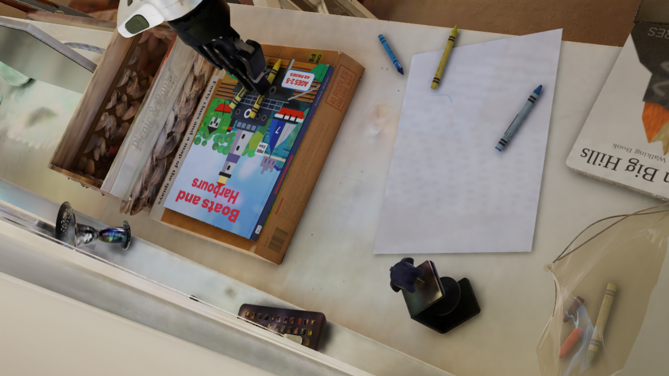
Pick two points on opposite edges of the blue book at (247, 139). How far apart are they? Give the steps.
Actual size ≈ 25.5 cm
Edge pixels: (209, 224), (285, 58)
Apparent size = √((285 - 209)² + (224 - 58)²) = 183 px
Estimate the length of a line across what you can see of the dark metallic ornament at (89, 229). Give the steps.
Actual size ≈ 10.9 cm
Edge pixels: (56, 219), (129, 243)
Apparent size = √((129 - 56)² + (243 - 219)²) = 77 px
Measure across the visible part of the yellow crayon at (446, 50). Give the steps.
Actual size ≈ 9.3 cm
Edge pixels: (432, 89), (456, 25)
Apparent size = √((456 - 432)² + (89 - 25)²) = 68 px
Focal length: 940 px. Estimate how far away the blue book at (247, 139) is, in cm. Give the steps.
Depth = focal length × actual size / apparent size = 940 × 25.5 / 183 = 131.0 cm
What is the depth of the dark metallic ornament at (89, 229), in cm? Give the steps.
Depth = focal length × actual size / apparent size = 940 × 10.9 / 77 = 133.1 cm
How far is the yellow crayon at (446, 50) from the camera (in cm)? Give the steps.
Depth = focal length × actual size / apparent size = 940 × 9.3 / 68 = 128.6 cm
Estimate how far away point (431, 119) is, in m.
1.18
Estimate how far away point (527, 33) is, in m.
2.57
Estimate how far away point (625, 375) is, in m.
0.91
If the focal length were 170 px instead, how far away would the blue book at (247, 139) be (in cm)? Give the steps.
Depth = focal length × actual size / apparent size = 170 × 25.5 / 183 = 23.7 cm
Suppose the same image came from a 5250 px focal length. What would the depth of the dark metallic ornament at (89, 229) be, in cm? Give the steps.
Depth = focal length × actual size / apparent size = 5250 × 10.9 / 77 = 743.2 cm
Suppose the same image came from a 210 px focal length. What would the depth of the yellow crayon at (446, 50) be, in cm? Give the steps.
Depth = focal length × actual size / apparent size = 210 × 9.3 / 68 = 28.7 cm
